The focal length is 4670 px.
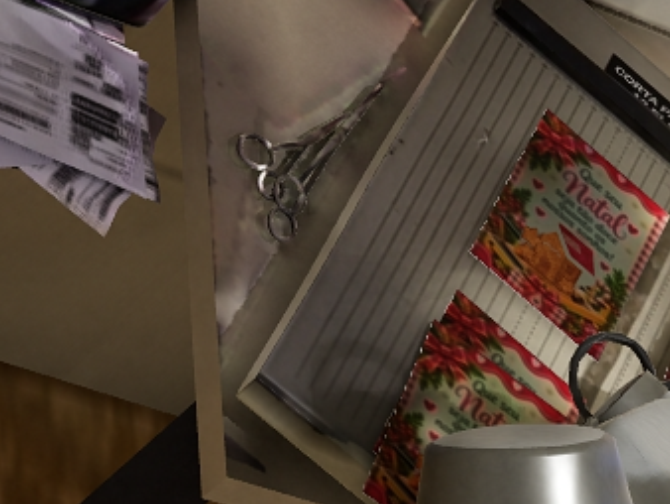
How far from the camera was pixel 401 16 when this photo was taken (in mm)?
2855

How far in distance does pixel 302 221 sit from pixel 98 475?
96.4 centimetres

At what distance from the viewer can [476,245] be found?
2723 mm

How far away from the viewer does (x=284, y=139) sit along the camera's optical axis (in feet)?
8.985

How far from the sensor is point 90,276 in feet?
11.677

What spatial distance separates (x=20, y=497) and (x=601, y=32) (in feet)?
2.825

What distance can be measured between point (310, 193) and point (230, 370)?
155mm

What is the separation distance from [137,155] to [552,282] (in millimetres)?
255

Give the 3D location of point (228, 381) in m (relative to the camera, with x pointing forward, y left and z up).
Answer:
(2.613, 0.059, -0.073)

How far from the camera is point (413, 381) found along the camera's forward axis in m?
2.628

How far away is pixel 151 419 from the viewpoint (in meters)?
3.707

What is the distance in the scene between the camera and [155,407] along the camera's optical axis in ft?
12.184

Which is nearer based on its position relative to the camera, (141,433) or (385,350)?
(385,350)

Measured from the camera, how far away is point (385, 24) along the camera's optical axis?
284.2cm

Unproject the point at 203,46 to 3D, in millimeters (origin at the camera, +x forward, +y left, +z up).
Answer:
(2739, 77, 120)
